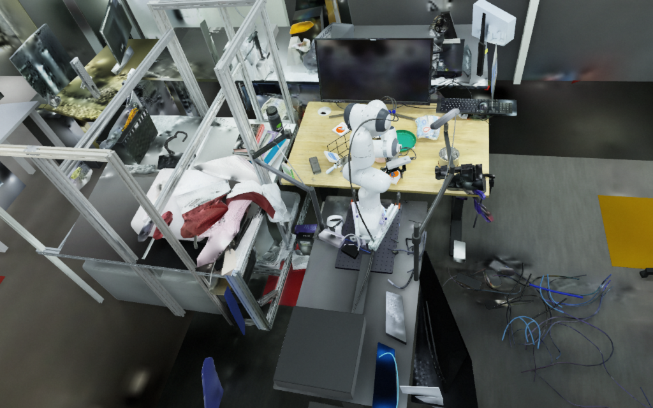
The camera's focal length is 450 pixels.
Operator: Please report the distance between the lens and point x=503, y=300.
Robot: 2.9 metres
Operator: Of the two, point x=301, y=50 and point x=255, y=154, which is closest to the camera?
Robot: point x=255, y=154
Operator: Let me know whether the black monitor near x=381, y=58 is farther from the camera than 1.3 metres. Write 1 for yes and 0 for no.
Robot: 1
